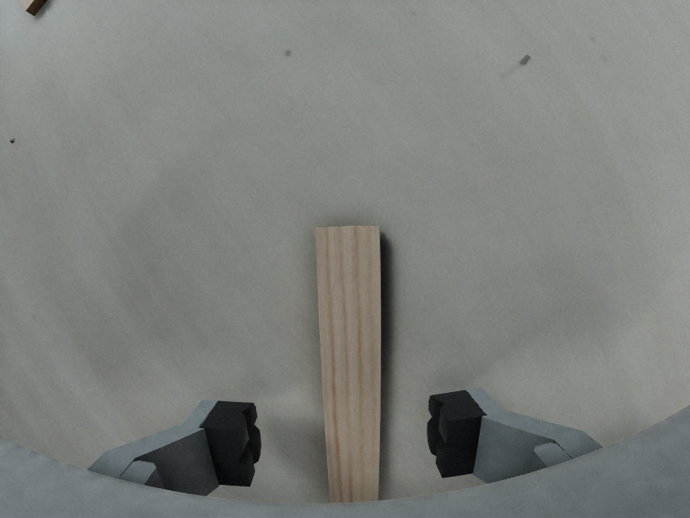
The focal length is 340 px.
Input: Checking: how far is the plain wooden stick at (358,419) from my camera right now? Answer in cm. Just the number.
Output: 9.8
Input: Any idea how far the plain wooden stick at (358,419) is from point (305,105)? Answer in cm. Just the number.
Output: 9.7
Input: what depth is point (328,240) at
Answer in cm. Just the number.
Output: 9.2
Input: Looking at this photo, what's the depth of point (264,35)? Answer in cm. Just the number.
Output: 9.2
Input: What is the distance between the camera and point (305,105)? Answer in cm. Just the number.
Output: 9.5
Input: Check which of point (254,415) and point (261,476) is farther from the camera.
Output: point (261,476)
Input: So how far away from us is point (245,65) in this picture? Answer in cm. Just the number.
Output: 9.3
